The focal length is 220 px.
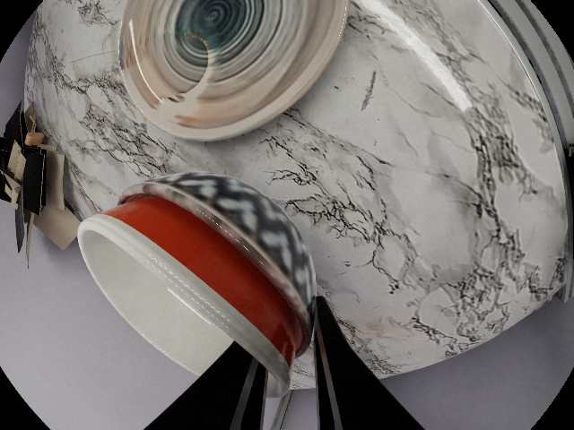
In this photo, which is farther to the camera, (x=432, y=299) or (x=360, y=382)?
(x=432, y=299)

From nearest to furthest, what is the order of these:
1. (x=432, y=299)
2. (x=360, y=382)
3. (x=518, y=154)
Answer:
(x=360, y=382), (x=518, y=154), (x=432, y=299)

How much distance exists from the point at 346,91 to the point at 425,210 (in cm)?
11.0

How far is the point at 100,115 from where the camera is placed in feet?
0.631

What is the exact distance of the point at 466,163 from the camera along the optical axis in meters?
0.127

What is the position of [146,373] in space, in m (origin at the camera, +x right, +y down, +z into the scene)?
(-0.333, 0.375, 0.363)

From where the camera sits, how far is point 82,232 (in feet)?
0.198

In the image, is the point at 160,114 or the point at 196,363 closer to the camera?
the point at 196,363

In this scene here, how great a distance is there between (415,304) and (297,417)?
1.782ft

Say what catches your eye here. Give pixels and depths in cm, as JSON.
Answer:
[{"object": "patterned bowl", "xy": [283, 249], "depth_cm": 7.4}, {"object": "beige angular panels", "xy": [38, 184], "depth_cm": 21.1}]

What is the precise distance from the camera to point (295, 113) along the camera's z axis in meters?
0.148

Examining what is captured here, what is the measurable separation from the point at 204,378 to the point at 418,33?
7.89 inches

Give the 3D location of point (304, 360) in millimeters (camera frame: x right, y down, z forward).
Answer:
(32, 270, 354)

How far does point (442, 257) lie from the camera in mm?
173

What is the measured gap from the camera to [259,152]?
172mm

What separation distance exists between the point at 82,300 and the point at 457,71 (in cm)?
72.7

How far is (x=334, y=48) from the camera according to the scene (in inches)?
3.84

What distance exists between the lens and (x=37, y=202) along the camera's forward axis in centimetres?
21.3
